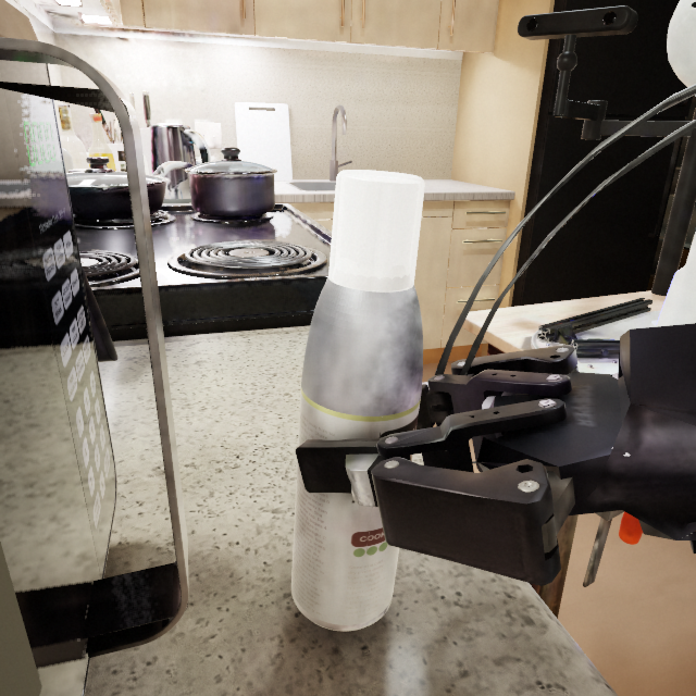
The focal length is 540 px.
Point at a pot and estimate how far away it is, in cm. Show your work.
Position in the image: (212, 190)
Edge pixels: (190, 193), (275, 194)
Apparent span = √((275 - 190)² + (194 - 193)²) = 85 px
Actual span ≈ 18.0 cm
Distance = focal length × actual span / apparent span = 540 × 18.0 / 85 = 114.4 cm
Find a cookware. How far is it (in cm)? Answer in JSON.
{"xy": [102, 174], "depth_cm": 107.2}
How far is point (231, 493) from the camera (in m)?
0.377
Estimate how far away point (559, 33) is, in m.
0.809
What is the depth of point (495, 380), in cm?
22.8
